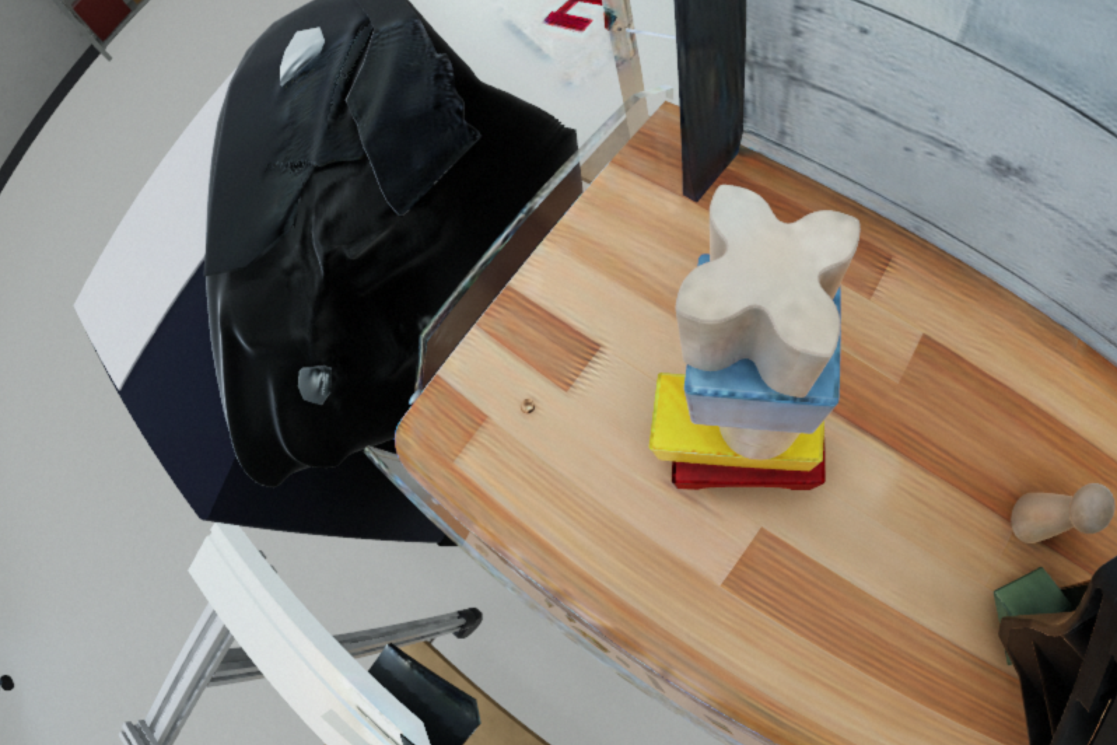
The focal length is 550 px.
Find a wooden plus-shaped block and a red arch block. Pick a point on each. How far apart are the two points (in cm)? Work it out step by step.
Wooden plus-shaped block: at (746, 308), depth: about 8.0 cm
Red arch block: at (708, 476), depth: about 20.7 cm
Difference in the image plane: about 6.6 cm
Depth difference = 20.7 - 8.0 = 12.7 cm
Straight-line distance = sqrt(difference in the image plane^2 + depth difference^2) = sqrt(6.6^2 + 12.7^2) = 14.3 cm
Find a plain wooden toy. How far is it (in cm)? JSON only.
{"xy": [1092, 518], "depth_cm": 14.7}
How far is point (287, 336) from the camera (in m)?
0.310
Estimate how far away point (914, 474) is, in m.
0.220
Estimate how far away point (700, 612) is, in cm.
21.2
